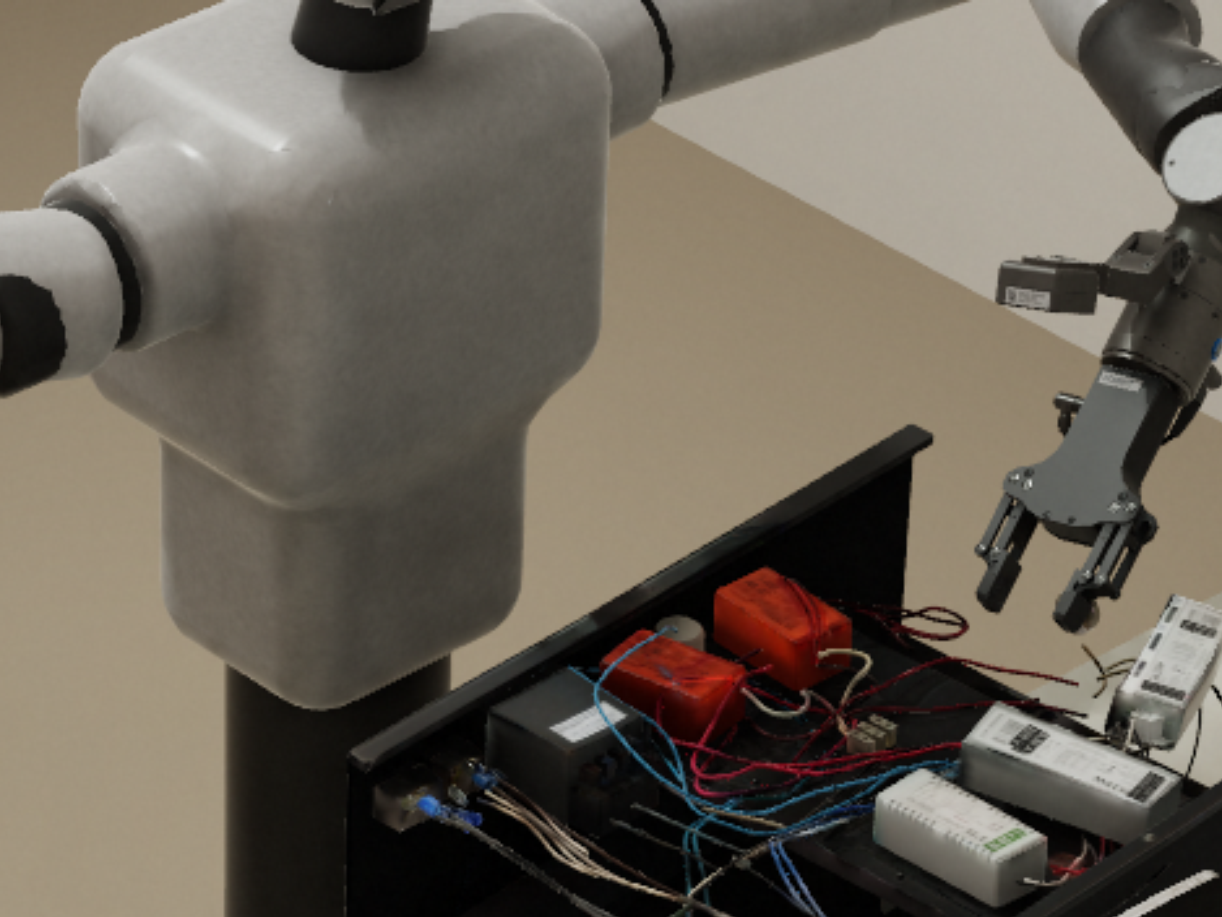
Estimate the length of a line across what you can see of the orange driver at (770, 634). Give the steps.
True span ≈ 7.3 cm
Edge pixels: (728, 583), (812, 684)
Span in the image = √((812 − 728)² + (684 − 583)²) = 131 px
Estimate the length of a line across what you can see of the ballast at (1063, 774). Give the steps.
True span ≈ 4.6 cm
Edge pixels: (1047, 817), (1080, 734)
Span in the image = √((1080 − 1047)² + (817 − 734)²) = 89 px
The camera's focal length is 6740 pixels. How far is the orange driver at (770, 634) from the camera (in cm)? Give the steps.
Depth = focal length × true span ÷ span in the image = 6740 × 7.3 ÷ 131 = 375.6 cm
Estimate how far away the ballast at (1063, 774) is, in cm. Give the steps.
Depth = focal length × true span ÷ span in the image = 6740 × 4.6 ÷ 89 = 348.4 cm
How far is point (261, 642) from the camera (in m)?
3.76
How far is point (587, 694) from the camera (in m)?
3.50
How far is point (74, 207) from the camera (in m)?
3.53
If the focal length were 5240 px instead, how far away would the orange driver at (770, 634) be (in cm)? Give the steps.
Depth = focal length × true span ÷ span in the image = 5240 × 7.3 ÷ 131 = 292.0 cm
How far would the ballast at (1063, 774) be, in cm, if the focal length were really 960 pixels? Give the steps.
Depth = focal length × true span ÷ span in the image = 960 × 4.6 ÷ 89 = 49.6 cm
